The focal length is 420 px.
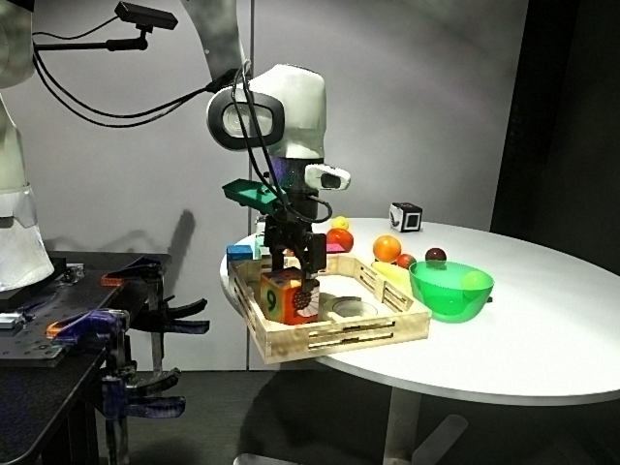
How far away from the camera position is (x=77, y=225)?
5.153ft

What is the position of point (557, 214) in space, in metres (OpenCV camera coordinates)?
(0.930, -0.067, 1.583)

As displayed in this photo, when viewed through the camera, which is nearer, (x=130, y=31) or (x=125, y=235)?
(x=130, y=31)

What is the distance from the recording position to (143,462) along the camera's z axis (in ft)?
4.346

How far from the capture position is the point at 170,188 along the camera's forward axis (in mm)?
1562

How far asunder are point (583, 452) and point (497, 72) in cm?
136.0

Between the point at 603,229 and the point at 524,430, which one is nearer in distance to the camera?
the point at 603,229

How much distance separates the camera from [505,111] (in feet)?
5.214

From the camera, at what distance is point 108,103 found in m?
1.463

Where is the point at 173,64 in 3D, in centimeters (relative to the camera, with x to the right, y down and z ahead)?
(-46.7, -57.7, 144.7)

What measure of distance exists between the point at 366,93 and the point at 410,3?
329 mm

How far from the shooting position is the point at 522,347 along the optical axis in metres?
0.695

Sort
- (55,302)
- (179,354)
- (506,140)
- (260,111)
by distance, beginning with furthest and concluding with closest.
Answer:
(179,354)
(506,140)
(55,302)
(260,111)

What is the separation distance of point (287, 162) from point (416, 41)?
1.118 m

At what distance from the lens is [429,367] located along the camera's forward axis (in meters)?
0.623

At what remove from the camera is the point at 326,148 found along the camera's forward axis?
5.153 feet

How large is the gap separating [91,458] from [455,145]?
147.3cm
